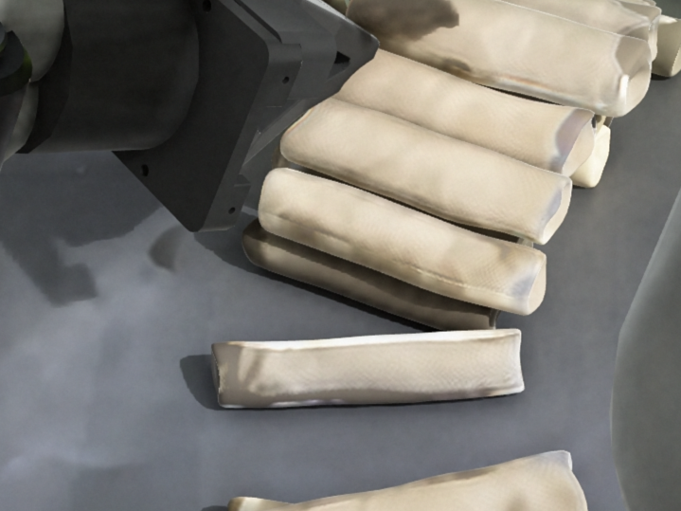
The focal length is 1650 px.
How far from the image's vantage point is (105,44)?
17.89 inches

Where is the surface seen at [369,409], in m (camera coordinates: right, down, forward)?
(0.010, 0.050, 0.536)

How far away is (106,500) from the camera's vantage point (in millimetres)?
515

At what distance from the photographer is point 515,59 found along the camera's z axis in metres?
0.56

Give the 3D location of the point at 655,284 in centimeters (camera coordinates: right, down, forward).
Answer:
(1.9, 0.2, 9.7)

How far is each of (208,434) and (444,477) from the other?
0.291 feet

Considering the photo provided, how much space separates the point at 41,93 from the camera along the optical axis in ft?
1.50

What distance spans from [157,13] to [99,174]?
0.15 meters

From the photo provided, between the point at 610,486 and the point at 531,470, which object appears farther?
the point at 610,486

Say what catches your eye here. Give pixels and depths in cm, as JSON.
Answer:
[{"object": "spring roll", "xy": [481, 372], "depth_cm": 52.4}]

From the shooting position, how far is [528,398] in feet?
1.76

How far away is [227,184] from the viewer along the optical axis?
479mm

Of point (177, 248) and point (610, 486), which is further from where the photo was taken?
point (177, 248)

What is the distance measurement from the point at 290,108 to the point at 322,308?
7.2 cm

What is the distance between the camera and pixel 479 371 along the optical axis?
20.63 inches

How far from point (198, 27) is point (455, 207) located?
4.39 inches

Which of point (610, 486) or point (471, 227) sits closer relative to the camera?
point (610, 486)

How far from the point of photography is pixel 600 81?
21.65 inches
